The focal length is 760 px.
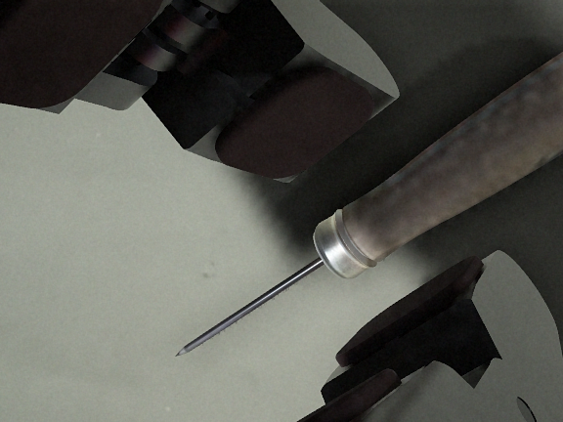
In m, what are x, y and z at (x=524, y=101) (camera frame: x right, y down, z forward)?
(0.053, -0.024, 0.167)

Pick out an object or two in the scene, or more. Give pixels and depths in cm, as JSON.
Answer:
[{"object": "awl", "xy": [534, 126], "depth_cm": 16.6}]

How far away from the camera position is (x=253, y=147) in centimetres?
15.7

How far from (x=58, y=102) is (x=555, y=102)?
0.339 ft

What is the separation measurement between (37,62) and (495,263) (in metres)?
0.09

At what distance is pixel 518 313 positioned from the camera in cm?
14.3

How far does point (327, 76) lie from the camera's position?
0.480 ft

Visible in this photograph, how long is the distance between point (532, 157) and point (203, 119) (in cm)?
7.4

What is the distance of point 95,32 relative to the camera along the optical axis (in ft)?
0.36

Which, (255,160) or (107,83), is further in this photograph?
(255,160)

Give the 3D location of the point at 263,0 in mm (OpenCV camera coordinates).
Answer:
(-3, -38, 139)

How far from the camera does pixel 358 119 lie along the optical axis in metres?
0.17

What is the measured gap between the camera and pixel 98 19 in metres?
0.11

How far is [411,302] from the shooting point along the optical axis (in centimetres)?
14.5

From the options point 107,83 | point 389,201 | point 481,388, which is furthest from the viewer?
point 389,201

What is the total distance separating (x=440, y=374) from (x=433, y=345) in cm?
3.4

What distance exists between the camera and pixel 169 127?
0.15 metres

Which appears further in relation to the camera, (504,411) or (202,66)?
(202,66)
